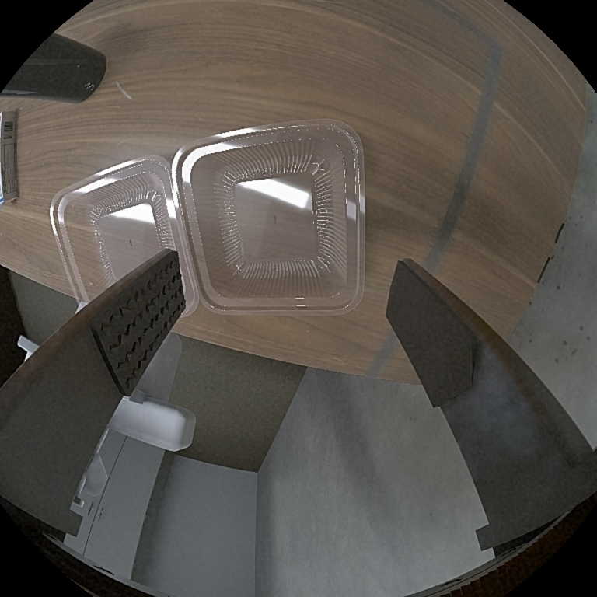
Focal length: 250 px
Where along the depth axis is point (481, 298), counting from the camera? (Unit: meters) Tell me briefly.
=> Along the camera's viewing axis, point (481, 298) is 0.272 meters out.
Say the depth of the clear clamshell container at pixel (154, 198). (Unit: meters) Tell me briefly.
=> Looking through the camera, the clear clamshell container at pixel (154, 198) is about 0.207 meters away.
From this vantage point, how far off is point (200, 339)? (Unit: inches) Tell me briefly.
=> Point (200, 339) has a depth from the camera of 11.5 inches.
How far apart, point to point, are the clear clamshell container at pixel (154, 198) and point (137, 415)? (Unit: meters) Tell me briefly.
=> The clear clamshell container at pixel (154, 198) and point (137, 415) sit about 0.452 meters from each other.
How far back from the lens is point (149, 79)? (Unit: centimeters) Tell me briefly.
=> The distance from the camera to point (149, 79) is 14.8 centimeters.
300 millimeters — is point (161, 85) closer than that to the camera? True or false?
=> True
